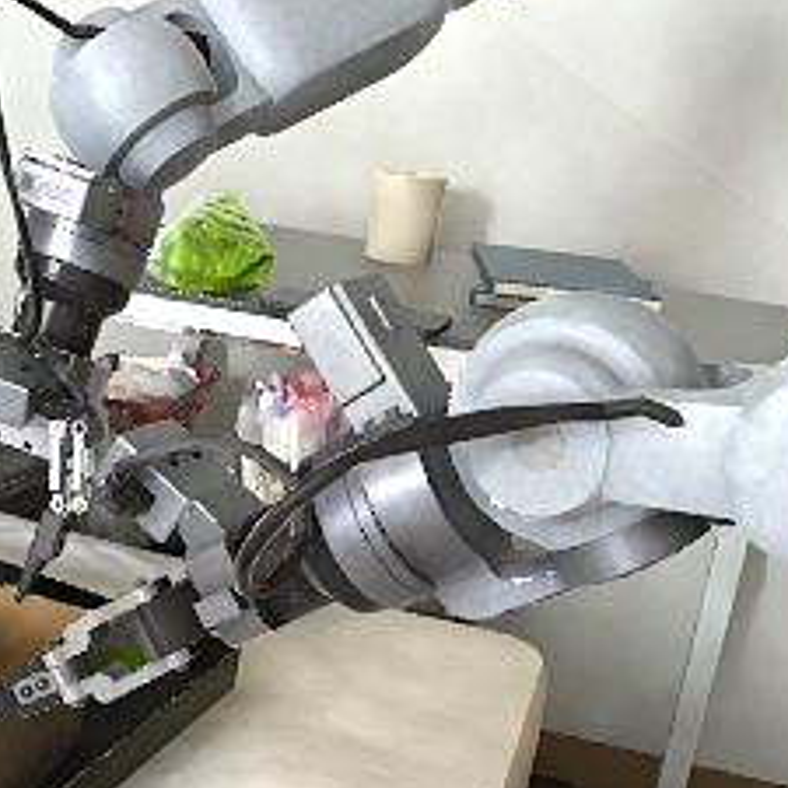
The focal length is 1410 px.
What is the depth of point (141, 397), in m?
1.470
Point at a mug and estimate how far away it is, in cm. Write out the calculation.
Position in the image: (408, 236)
Edge pixels: (396, 261), (411, 172)
Span in the image = √((411 − 396)² + (261 − 172)²) = 90 px
Physical span ≈ 8.9 cm
Depth = focal length × physical span ÷ span in the image = 1410 × 8.9 ÷ 90 = 139.4 cm
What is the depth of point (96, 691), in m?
0.583
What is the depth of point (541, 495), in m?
0.495
